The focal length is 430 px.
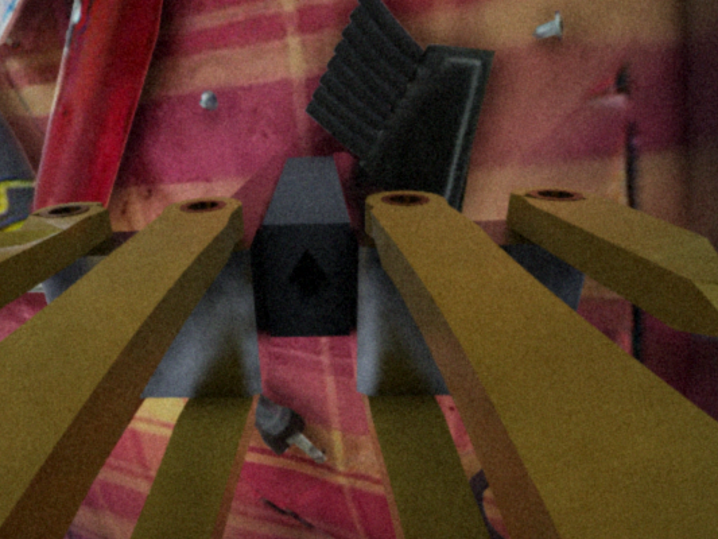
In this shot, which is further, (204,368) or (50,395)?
(204,368)

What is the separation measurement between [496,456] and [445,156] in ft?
0.346

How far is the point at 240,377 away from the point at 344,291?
0.022m

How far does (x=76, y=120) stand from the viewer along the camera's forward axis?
119mm

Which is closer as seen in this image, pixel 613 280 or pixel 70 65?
pixel 613 280

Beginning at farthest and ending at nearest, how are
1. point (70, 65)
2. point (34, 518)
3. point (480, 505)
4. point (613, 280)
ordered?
point (480, 505), point (70, 65), point (613, 280), point (34, 518)

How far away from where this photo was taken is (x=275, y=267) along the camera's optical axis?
68 mm

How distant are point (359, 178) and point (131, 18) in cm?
7.9

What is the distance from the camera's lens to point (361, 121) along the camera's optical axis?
116mm

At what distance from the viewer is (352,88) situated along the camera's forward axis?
0.113m

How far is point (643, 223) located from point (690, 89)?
0.261 feet

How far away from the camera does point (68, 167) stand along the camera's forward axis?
0.416ft

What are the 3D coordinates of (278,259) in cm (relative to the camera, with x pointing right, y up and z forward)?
(-1.3, 0.2, 6.7)

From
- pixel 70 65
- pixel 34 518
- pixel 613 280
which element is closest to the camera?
pixel 34 518

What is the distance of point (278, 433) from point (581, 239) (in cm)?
15.0

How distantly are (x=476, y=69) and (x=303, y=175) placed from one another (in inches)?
1.91

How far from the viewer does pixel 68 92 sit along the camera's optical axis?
11.5 centimetres

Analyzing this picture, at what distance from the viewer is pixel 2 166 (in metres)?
0.136

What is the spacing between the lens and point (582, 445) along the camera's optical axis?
1.9 centimetres

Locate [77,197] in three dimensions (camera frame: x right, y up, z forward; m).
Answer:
(-0.095, 0.024, 0.133)

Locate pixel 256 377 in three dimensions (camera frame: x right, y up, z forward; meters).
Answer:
(-0.015, -0.015, 0.059)

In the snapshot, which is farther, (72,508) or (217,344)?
(217,344)

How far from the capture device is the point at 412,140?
0.386ft
